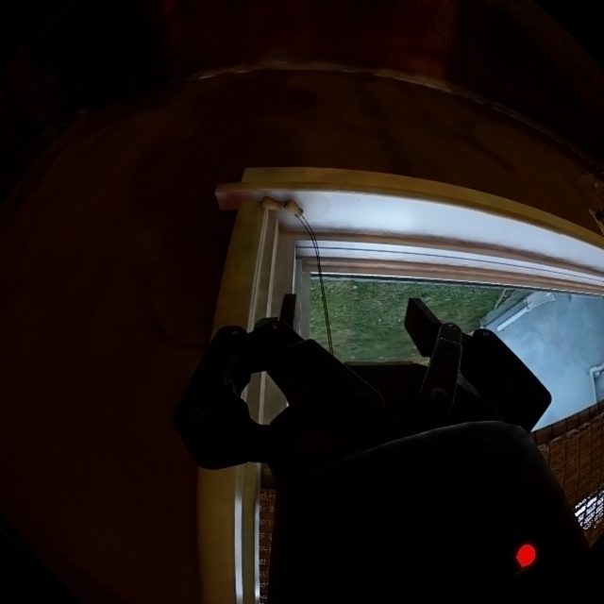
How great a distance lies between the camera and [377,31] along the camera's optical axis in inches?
24.61

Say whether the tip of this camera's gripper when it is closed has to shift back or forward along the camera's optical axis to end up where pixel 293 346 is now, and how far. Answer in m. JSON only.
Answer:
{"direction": "back", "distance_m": 0.075}

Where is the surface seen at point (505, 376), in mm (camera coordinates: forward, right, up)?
(88, 90, -33)

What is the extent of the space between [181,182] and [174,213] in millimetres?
87

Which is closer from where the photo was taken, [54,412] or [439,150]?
[54,412]

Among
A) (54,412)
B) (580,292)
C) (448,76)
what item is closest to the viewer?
(54,412)

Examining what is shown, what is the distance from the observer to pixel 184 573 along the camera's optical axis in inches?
6.27

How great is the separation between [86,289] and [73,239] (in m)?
0.161

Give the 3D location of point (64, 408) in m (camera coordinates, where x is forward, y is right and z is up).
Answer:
(0.237, -0.333, -0.149)

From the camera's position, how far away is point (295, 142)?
0.472 metres

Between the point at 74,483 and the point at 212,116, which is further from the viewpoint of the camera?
the point at 212,116

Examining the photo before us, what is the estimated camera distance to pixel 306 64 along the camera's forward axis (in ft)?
2.568

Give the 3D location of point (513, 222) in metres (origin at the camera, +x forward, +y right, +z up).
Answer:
(0.348, 0.382, 0.144)

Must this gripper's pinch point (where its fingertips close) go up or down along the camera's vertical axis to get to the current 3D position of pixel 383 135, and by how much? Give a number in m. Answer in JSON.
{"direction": "up", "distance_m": 0.386}

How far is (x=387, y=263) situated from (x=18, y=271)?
817 mm

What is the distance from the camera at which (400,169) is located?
1.431 feet

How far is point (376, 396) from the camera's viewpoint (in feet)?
0.237

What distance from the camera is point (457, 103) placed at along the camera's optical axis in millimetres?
700

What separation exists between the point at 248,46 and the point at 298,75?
31.8 cm

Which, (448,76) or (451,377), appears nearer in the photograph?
(451,377)

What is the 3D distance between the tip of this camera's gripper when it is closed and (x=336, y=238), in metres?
0.273

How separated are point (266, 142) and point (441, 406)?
0.559m

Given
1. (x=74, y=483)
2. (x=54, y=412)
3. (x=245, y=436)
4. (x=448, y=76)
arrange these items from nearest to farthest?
(x=245, y=436) < (x=74, y=483) < (x=54, y=412) < (x=448, y=76)

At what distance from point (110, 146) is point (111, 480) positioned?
0.829 m

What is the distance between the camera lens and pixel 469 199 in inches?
14.78

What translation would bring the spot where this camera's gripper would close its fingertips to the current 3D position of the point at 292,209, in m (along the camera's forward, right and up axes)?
(0.186, -0.047, 0.134)

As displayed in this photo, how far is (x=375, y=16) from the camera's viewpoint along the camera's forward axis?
0.561 m
